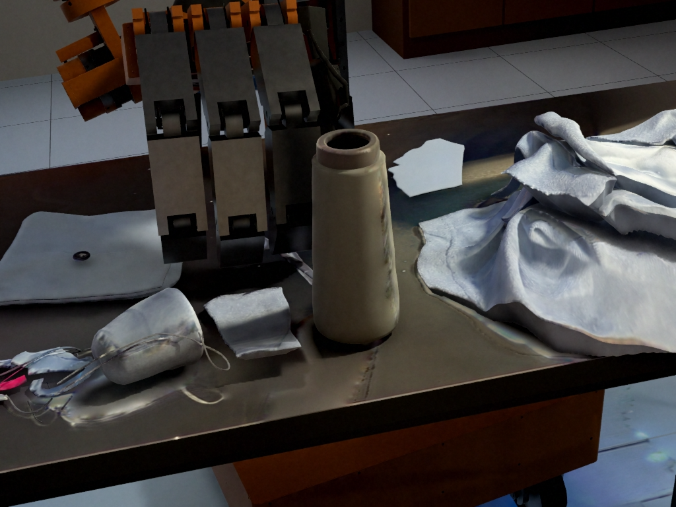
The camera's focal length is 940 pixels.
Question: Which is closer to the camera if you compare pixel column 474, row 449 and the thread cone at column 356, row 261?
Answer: The thread cone at column 356, row 261 is in front.

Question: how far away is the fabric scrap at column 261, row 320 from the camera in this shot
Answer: 59.0 centimeters from the camera.

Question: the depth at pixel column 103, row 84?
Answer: Around 111.6 centimeters.

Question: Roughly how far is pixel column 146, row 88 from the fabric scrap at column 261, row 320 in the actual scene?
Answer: Roughly 15.9 centimeters.

